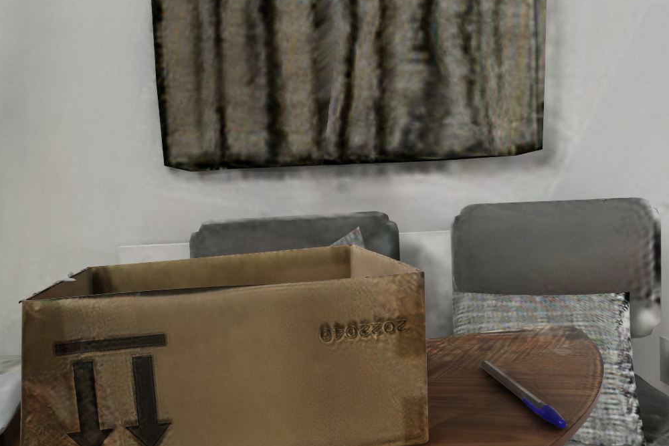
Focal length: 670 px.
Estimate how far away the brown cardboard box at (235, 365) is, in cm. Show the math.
Real size ~ 23.1 cm
Endpoints: (21, 384), (426, 349)
Apparent size = sqrt((426 - 21)**2 + (384 - 349)**2) = 407 px
Depth = focal length * real size / apparent size = 670 * 23.1 / 407 = 38.0 cm
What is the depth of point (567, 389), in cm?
49.4
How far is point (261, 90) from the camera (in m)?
2.123
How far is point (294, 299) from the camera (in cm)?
38.7
